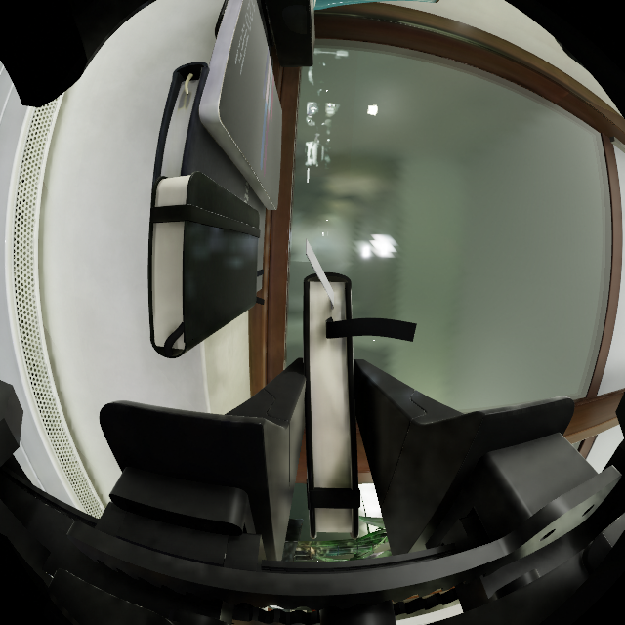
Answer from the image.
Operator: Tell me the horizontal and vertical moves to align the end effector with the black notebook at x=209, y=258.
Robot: Left 4.7 centimetres, up 4.4 centimetres
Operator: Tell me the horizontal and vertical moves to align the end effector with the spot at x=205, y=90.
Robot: Left 5.5 centimetres, up 12.7 centimetres
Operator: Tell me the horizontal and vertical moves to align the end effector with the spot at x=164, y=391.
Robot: Left 12.3 centimetres, down 6.4 centimetres
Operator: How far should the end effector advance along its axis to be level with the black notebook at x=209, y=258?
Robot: 1.1 centimetres
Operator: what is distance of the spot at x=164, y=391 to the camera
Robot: 19.7 centimetres
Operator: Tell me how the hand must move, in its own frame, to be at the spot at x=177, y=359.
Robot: Left 10.5 centimetres, down 3.6 centimetres, forward 7.6 centimetres
